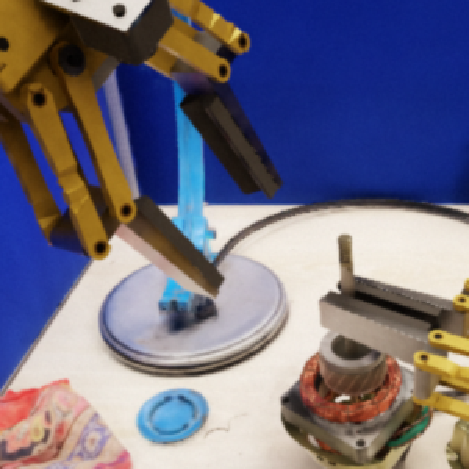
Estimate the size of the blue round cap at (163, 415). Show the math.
Actual span ~ 6.1 cm
Opposite edges: (136, 415), (207, 415)
Apparent span = 207 - 136 = 71 px
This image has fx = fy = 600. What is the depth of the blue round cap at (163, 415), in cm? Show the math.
Distance = focal length * actual span / apparent span = 600 * 6.1 / 71 = 51.5 cm
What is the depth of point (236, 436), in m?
0.49
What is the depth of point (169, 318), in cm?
58.8
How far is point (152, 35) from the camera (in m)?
0.20
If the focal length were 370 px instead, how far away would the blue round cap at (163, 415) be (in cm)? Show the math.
Distance = focal length * actual span / apparent span = 370 * 6.1 / 71 = 31.8 cm
